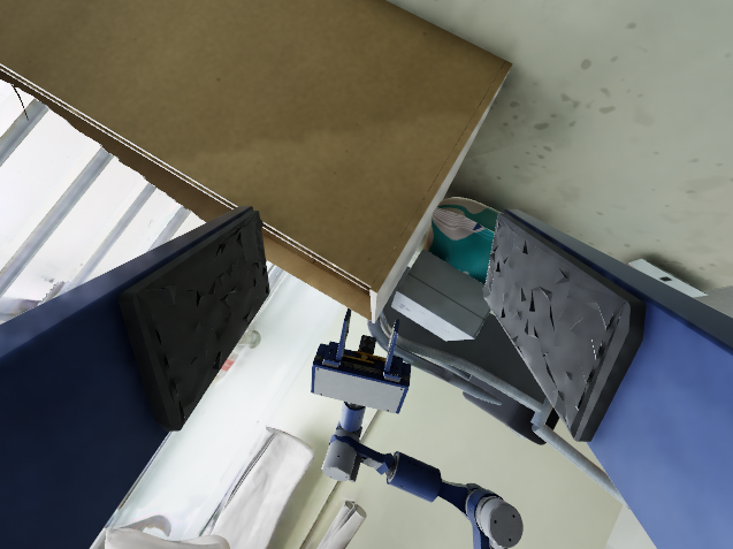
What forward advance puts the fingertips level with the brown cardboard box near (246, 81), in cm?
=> approximately 6.0cm
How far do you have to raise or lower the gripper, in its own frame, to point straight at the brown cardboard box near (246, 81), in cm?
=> up by 5.0cm
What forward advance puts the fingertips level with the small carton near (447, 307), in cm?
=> approximately 9.5cm
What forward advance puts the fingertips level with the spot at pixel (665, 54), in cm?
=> approximately 3.5cm
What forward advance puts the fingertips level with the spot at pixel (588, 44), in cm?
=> approximately 4.7cm
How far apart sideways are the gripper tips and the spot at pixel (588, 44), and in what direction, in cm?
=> right by 7.0cm
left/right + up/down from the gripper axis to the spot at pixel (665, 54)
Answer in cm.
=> right by 8.8cm, up by 5.3cm
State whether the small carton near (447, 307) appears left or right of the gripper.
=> right
